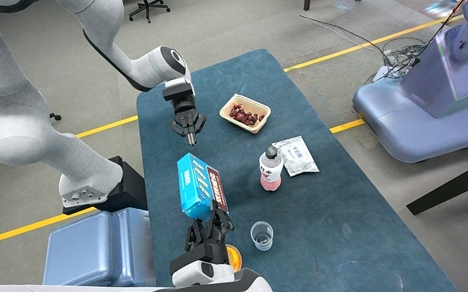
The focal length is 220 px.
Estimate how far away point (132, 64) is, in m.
0.687
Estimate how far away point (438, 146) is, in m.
1.193
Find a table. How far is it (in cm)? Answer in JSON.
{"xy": [441, 195], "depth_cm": 108.0}
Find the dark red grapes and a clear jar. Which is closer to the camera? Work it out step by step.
Dark red grapes: pixel (249, 117), depth ~ 85.0 cm
Clear jar: pixel (262, 234), depth ~ 65.2 cm
Comparison: 65.2 < 85.0
Answer: clear jar
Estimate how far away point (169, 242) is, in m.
0.678
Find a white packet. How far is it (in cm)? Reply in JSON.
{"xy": [297, 161], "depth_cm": 73.3}
